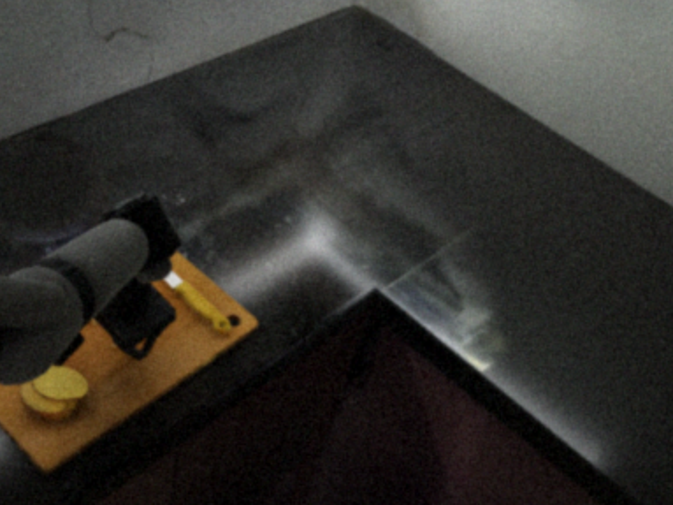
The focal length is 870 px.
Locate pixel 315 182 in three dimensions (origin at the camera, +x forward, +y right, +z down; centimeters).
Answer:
(135.1, -3.4, -10.9)

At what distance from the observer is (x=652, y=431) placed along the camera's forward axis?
44.53 inches

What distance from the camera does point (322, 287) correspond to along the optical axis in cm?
119.6

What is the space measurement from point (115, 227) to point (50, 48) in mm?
610

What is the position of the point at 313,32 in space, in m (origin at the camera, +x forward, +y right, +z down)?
(1.662, -0.045, -0.418)

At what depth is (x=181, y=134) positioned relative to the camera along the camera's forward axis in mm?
1371

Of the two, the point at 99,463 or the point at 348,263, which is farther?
the point at 348,263

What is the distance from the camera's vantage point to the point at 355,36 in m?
1.681

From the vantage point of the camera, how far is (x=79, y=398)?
0.964 metres

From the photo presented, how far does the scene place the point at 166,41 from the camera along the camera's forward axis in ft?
4.637

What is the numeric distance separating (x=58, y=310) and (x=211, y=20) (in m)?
0.971

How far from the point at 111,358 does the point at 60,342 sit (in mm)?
431

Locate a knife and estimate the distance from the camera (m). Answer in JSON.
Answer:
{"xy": [183, 287], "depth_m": 1.117}

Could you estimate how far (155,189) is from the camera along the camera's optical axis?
1.270 m

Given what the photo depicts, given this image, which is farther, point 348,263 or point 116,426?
point 348,263

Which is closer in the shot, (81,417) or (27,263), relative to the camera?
(81,417)

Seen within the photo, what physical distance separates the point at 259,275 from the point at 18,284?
632 millimetres

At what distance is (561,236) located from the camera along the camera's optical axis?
4.503 feet
